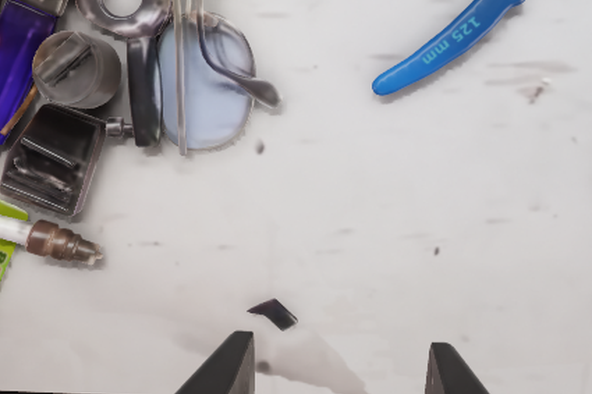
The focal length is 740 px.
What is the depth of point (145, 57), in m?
0.337
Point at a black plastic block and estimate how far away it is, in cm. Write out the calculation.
Location: (50, 153)
Edges: (29, 204), (87, 114)
Size in the image = √((87 − 29)² + (204 − 114)²) = 107 px
True size ≈ 5.2 cm
Depth = focal length × true size ÷ size in the image = 740 × 5.2 ÷ 107 = 36.0 cm
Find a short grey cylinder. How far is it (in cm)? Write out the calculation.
Location: (88, 77)
Edges: (32, 69), (121, 69)
Size in the image = 121 − 32 = 89 px
True size ≈ 3.8 cm
Depth = focal length × true size ÷ size in the image = 740 × 3.8 ÷ 89 = 31.6 cm
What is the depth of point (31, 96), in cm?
34.6
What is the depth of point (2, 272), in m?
0.362
